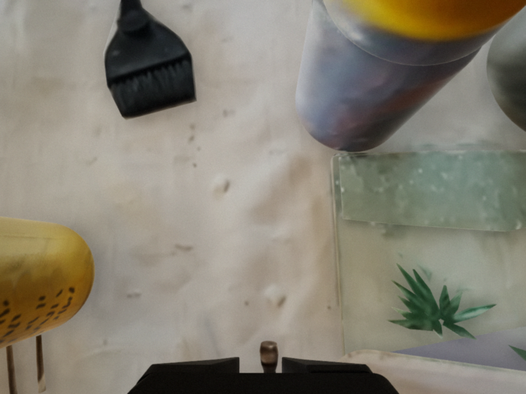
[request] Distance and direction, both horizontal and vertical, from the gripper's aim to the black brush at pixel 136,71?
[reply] Left 80 mm / up 174 mm
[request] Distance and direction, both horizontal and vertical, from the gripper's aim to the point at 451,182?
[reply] Right 116 mm / up 101 mm
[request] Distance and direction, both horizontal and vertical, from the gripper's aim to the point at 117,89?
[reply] Left 91 mm / up 161 mm
